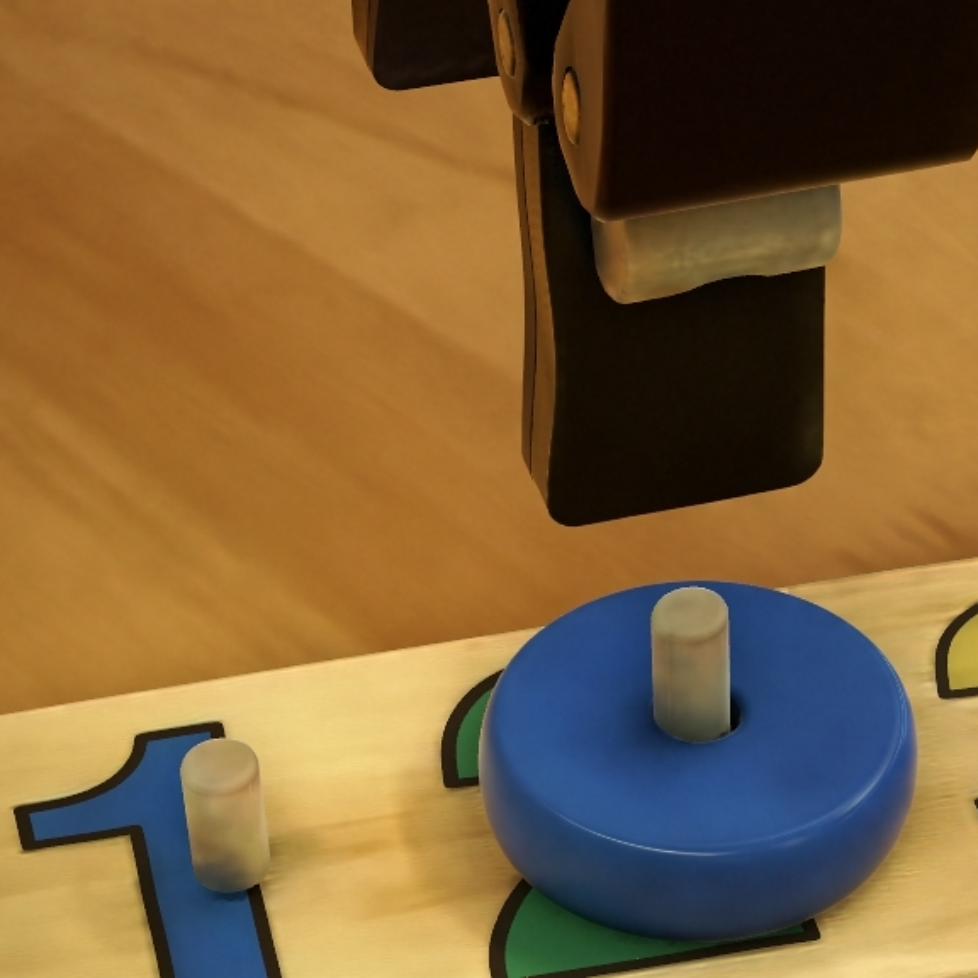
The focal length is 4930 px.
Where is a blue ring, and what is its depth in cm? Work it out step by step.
Pixel: (771, 797)
Endpoints: (478, 761), (918, 761)
Size in the image = 918 - 478 = 440 px
Physical size ≈ 3.8 cm
Distance = focal length × physical size / size in the image = 4930 × 3.8 / 440 = 42.6 cm
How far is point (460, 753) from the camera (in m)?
0.438
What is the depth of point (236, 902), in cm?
42.4
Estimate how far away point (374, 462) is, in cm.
49.1
